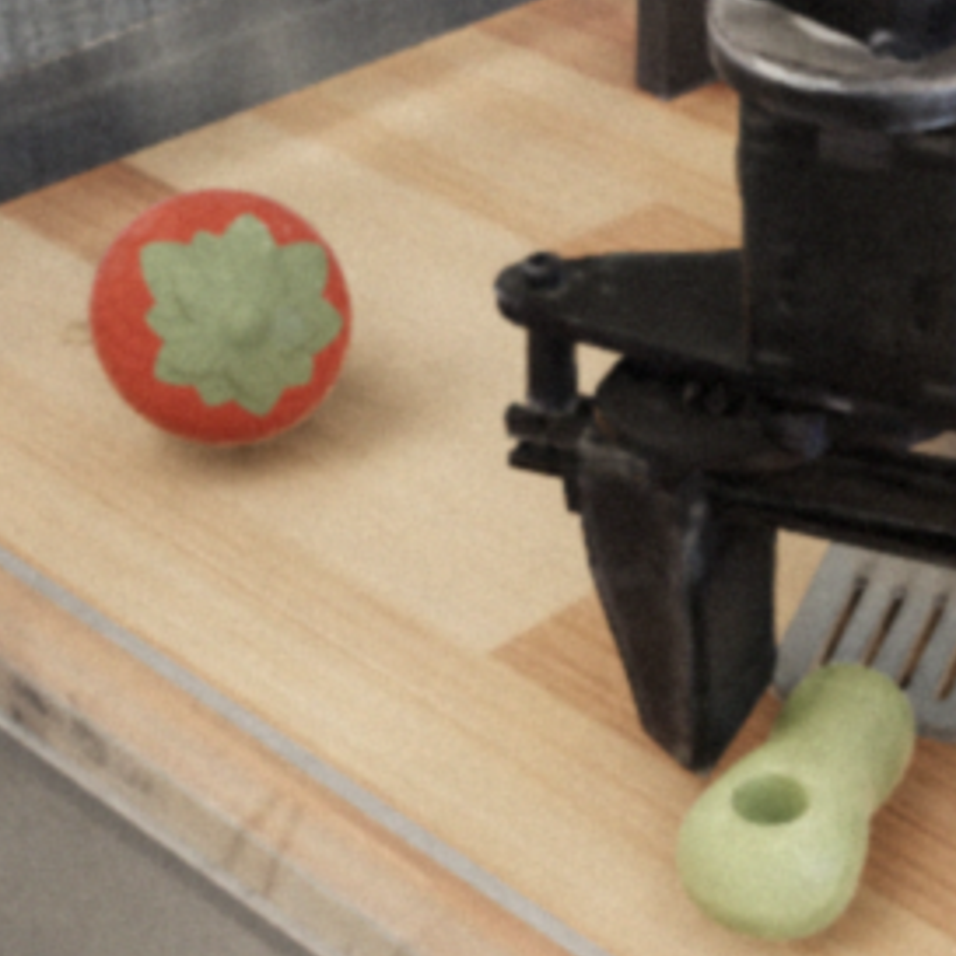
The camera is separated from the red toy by 41.1 centimetres.
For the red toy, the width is 4.1 centimetres.
